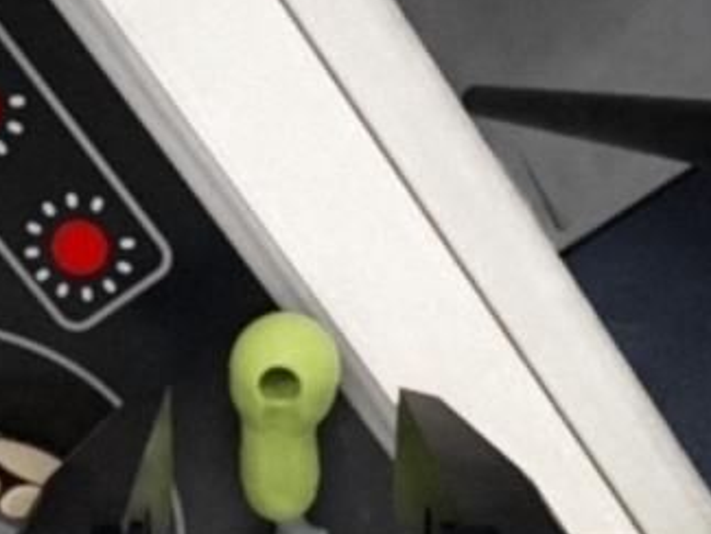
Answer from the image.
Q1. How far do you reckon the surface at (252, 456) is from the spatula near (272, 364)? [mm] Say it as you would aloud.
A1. Twenty-four millimetres.

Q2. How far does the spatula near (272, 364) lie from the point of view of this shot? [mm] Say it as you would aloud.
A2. One hundred fifty millimetres.

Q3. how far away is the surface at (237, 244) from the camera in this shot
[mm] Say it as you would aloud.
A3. One hundred sixty-six millimetres.

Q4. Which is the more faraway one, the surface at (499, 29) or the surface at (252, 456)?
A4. The surface at (499, 29).

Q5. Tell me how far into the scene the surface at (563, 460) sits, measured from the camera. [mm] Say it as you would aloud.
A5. One hundred eighty-nine millimetres.

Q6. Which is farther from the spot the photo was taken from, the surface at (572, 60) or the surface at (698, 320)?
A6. The surface at (572, 60).

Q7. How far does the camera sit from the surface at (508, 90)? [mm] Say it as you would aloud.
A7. Seven hundred forty-nine millimetres.

